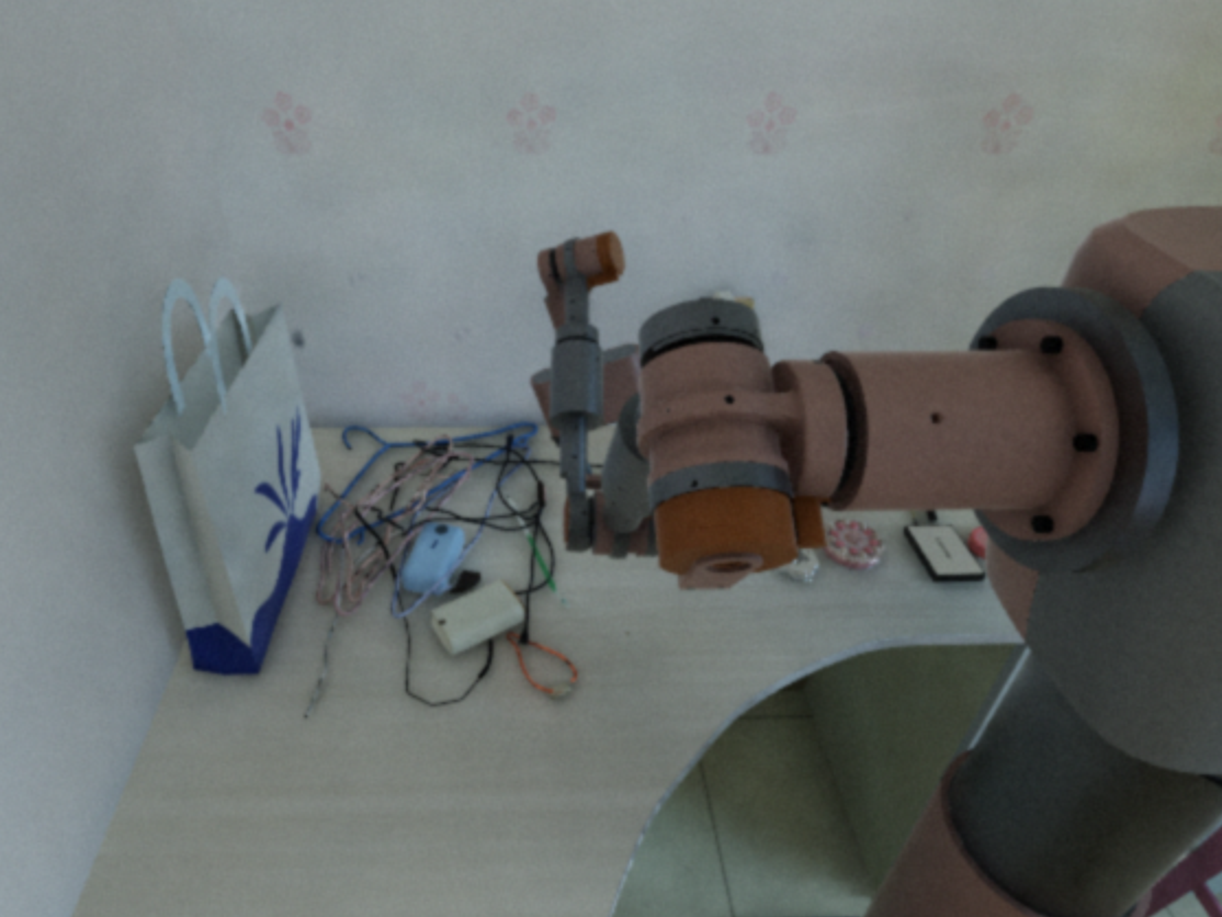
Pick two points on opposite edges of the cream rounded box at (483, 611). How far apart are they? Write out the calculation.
Actual span: about 10.9 cm
Edges: (438, 634), (517, 596)
Span in pixels = sqrt((517 - 438)^2 + (634 - 596)^2) = 88 px
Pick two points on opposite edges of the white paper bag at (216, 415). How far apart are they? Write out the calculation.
Actual span: about 45.1 cm
Edges: (186, 280), (269, 644)
Span in pixels = sqrt((269 - 186)^2 + (644 - 280)^2) = 373 px
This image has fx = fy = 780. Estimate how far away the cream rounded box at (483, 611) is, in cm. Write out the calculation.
Depth = focal length * actual span / span in pixels = 780 * 10.9 / 88 = 96.6 cm
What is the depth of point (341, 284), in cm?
119.5
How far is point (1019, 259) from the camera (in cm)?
120.1
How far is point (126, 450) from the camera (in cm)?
83.6
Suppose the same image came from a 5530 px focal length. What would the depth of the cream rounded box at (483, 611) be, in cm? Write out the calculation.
Depth = focal length * actual span / span in pixels = 5530 * 10.9 / 88 = 685.0 cm
